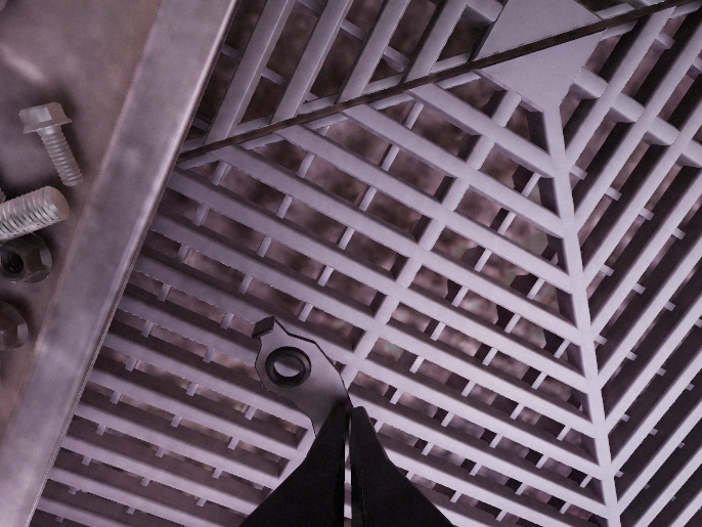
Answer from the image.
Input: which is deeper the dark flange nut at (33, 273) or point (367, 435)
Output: It would be the dark flange nut at (33, 273).
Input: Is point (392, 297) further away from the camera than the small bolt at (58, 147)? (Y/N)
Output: Y
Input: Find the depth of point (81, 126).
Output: Point (81, 126) sits about 12.1 cm away.
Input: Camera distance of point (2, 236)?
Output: The depth is 11.8 cm.
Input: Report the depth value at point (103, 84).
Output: About 11.9 cm.
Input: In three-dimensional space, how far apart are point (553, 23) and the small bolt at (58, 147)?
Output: My estimate is 12.6 cm.
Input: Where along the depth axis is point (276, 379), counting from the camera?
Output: Close to 11.3 cm.
